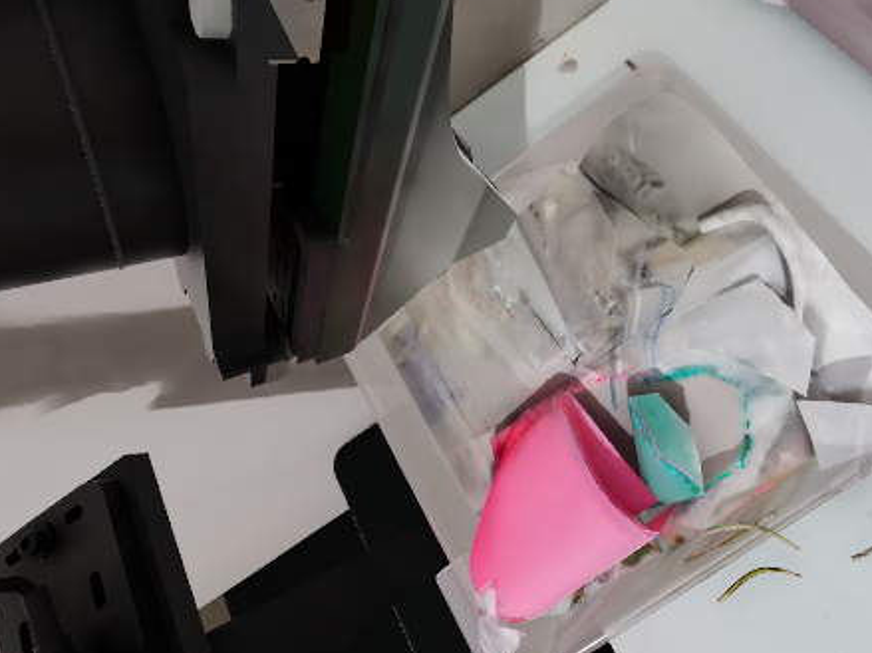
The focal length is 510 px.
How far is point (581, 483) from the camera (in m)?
0.152
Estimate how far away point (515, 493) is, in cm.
16.0
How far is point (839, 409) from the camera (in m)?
0.149
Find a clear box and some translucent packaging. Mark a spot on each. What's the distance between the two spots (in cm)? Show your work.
Clear box: at (451, 509), depth ≈ 17.9 cm
Translucent packaging: at (777, 358), depth ≈ 16.3 cm
Offset in the image plane ≈ 11.8 cm
Depth offset = 17.9 - 16.3 = 1.6 cm
Straight-line distance = √(offset in the image plane² + depth offset²) = √(11.8² + 1.6²) = 11.9 cm
